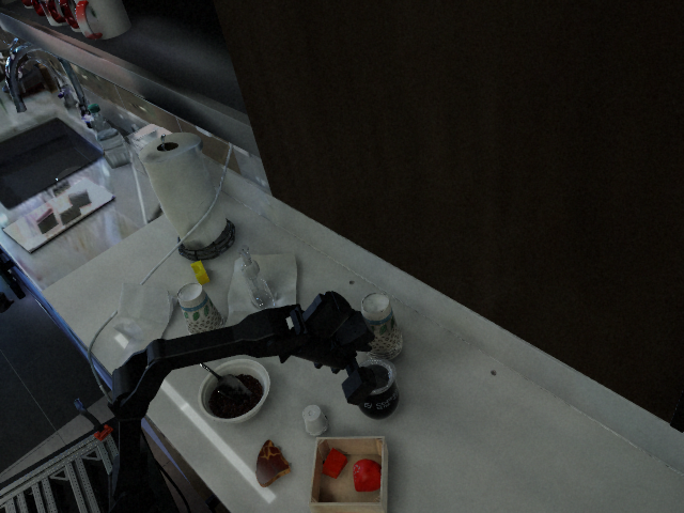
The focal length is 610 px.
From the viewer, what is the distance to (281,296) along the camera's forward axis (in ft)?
5.052

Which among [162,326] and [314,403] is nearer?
[314,403]

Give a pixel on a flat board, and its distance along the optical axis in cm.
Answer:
(59, 219), 195.2 cm

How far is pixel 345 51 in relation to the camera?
54.1 centimetres

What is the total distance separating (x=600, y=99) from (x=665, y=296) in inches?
6.07

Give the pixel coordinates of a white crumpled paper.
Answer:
(138, 313)

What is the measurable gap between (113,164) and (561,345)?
6.218ft

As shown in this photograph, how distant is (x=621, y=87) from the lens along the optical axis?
370 millimetres

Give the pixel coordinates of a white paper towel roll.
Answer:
[179, 202]

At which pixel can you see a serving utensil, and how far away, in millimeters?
(238, 392), 1322 millimeters

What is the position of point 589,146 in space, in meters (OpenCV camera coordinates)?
(0.166, -0.074, 0.412)

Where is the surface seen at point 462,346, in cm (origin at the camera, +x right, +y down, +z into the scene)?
(26.5, 19.9, 134.8)

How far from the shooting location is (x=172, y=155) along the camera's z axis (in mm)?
1497

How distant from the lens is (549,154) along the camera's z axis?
440 mm

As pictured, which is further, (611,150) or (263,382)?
(263,382)

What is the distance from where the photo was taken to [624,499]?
1.059 meters

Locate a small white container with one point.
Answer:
(321, 425)

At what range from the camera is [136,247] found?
1792 millimetres

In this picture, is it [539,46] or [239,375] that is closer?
[539,46]

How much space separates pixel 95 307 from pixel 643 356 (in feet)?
4.775

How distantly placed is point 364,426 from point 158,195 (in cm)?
78.7

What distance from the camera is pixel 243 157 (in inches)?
67.03
